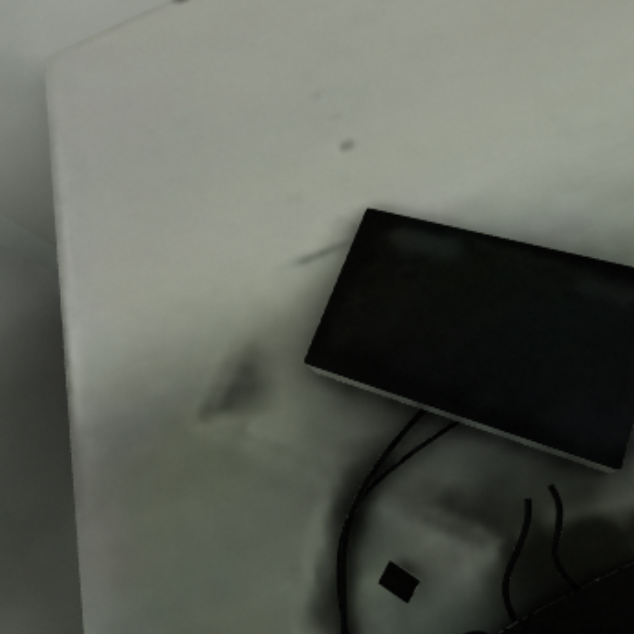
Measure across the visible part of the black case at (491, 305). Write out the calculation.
Physical size ≈ 11.5 cm
Edge pixels: (461, 421), (509, 239)
Apparent size = sqrt((509 - 461)^2 + (421 - 239)^2) = 188 px
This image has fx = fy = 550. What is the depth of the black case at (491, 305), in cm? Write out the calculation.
Distance = focal length * physical size / apparent size = 550 * 11.5 / 188 = 33.6 cm
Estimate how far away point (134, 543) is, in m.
0.364
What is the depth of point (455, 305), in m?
0.331
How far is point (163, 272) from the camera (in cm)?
42.9
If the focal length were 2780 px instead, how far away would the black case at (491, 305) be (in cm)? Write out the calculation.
Distance = focal length * physical size / apparent size = 2780 * 11.5 / 188 = 170.1 cm
